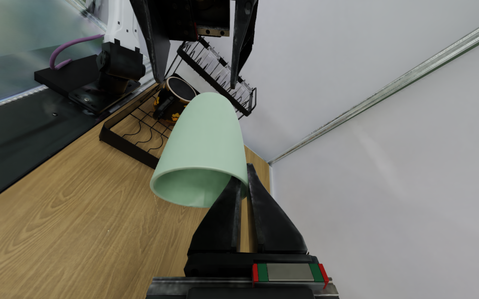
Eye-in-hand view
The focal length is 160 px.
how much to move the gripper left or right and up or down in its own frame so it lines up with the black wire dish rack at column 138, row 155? Left: 259 millimetres, then down: 109 millimetres
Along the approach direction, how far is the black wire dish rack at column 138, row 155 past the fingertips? Roughly 224 millimetres
